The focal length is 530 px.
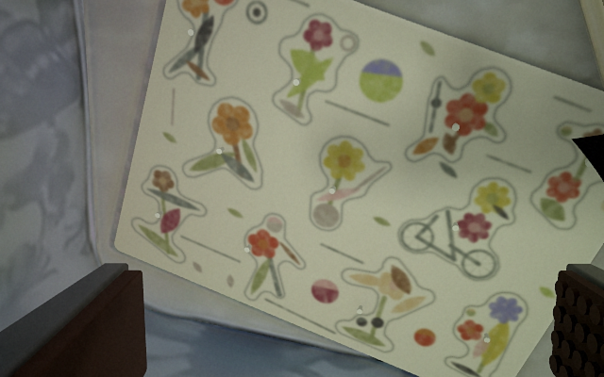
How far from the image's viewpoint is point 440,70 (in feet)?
1.019

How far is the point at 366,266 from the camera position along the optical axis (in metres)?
0.370

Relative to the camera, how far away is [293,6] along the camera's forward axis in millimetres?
318

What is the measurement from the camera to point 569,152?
1.017 feet

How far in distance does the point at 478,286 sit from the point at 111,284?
0.308 meters

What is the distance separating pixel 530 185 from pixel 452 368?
0.486ft

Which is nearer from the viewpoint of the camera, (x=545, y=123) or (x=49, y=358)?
(x=49, y=358)

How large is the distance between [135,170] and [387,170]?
181mm

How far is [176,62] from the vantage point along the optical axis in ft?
1.143

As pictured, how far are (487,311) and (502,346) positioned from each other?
0.029m

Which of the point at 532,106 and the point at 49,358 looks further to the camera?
the point at 532,106

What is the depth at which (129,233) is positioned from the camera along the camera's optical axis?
0.409 metres

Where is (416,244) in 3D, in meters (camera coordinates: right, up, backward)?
(0.076, -0.037, -0.354)

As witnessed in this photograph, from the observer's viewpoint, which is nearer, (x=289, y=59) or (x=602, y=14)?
(x=602, y=14)

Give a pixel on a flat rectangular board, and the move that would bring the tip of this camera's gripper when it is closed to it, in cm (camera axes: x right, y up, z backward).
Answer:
(530, 245), offset (13.5, -1.3, -22.3)

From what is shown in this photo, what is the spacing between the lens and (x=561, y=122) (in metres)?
0.305

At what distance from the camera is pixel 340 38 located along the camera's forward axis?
318mm

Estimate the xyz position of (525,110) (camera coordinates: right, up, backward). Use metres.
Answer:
(0.128, 0.045, -0.308)
